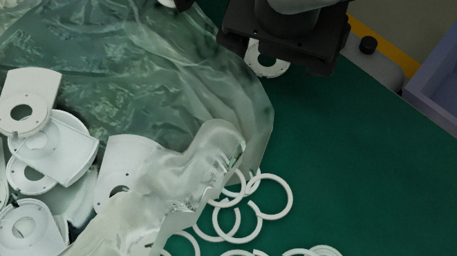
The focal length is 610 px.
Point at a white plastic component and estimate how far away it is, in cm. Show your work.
Position in the image: (69, 147)
Endpoints: (37, 171), (65, 123)
Size in pixels = √((65 − 37)² + (171 − 123)²) = 56 px
Real size ≈ 5.6 cm
Depth = focal length × real size / size in pixels = 610 × 5.6 / 56 = 61.0 cm
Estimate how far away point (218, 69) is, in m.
0.667
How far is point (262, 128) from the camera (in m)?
0.629
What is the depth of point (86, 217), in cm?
58.1
